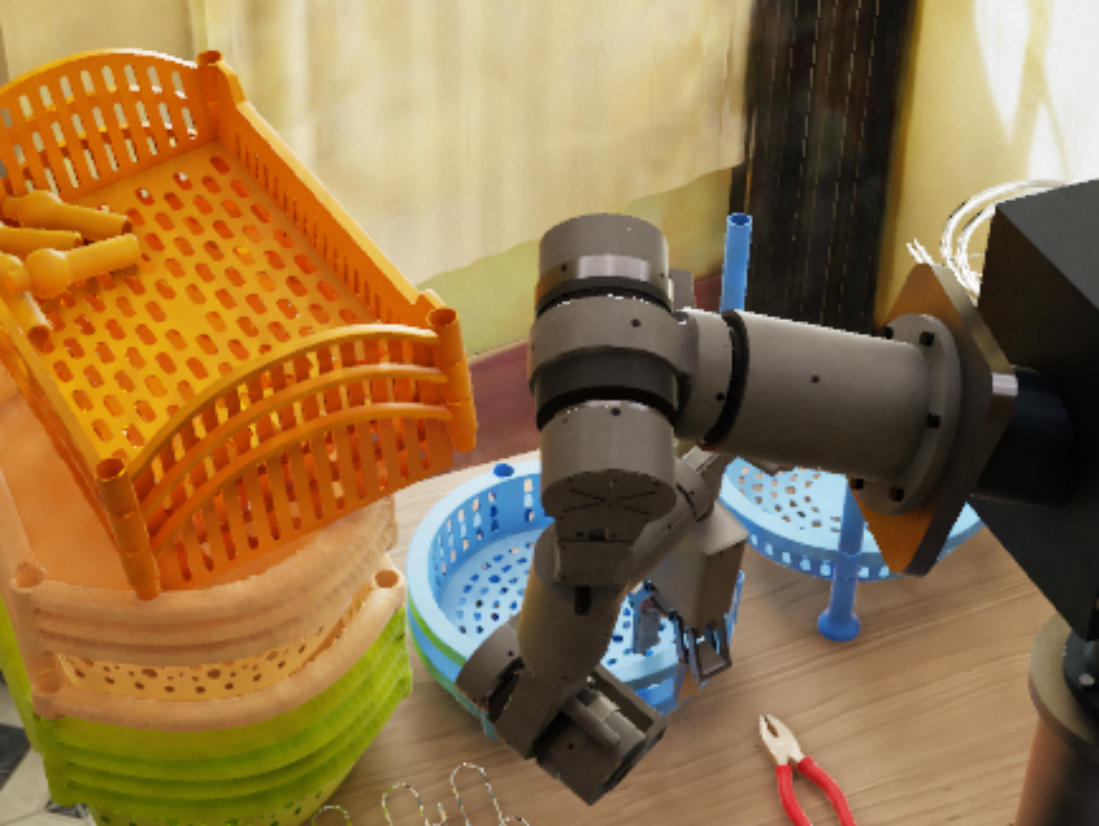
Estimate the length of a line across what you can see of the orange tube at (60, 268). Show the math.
Real size ~ 11.4 cm
Opposite edges: (8, 286), (136, 243)
Apparent size = sqrt((136 - 8)**2 + (286 - 243)**2) = 135 px
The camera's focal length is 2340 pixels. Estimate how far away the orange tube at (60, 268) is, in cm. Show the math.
Depth = focal length * real size / apparent size = 2340 * 11.4 / 135 = 197.6 cm
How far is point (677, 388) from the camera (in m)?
1.29
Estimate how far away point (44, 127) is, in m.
1.97
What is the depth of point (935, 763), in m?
2.03
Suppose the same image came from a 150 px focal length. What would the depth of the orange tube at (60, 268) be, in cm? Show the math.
Depth = focal length * real size / apparent size = 150 * 11.4 / 135 = 12.7 cm
